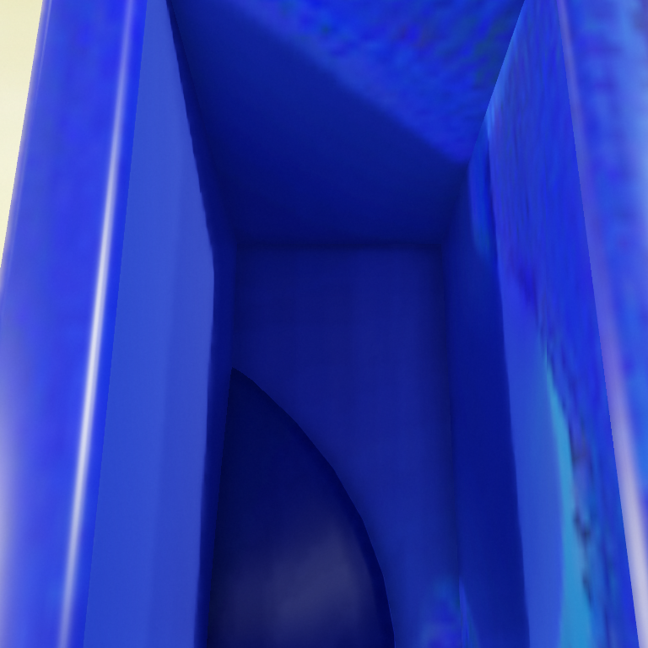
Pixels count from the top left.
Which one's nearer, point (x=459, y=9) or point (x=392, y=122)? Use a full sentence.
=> The nearer to the camera, of point (x=459, y=9) and point (x=392, y=122), is point (x=459, y=9).
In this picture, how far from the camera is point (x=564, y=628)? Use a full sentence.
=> The image puts point (x=564, y=628) at a depth of 3 in.
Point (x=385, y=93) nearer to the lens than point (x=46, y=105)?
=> no
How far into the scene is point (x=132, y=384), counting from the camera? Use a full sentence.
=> The camera is separated from point (x=132, y=384) by 3 in.
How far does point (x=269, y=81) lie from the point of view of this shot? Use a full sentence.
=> Measured from the camera, point (x=269, y=81) is 4 in away.
